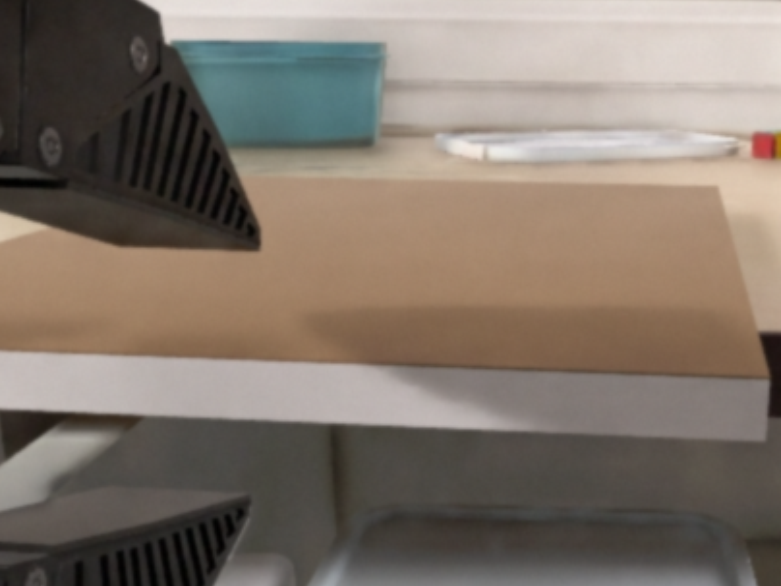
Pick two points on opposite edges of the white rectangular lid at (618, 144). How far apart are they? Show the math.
Actual size: about 18.6 cm
Edges: (438, 149), (738, 141)
Size in the image = sqrt((738 - 438)^2 + (149 - 141)^2) = 300 px
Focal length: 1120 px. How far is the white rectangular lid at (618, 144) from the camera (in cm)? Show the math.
Depth = focal length * actual size / size in the image = 1120 * 18.6 / 300 = 69.4 cm
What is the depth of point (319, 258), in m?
0.29
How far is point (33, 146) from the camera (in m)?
0.13
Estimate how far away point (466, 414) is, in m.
0.20
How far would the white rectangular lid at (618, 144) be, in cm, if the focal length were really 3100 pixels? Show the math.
Depth = focal length * actual size / size in the image = 3100 * 18.6 / 300 = 192.2 cm
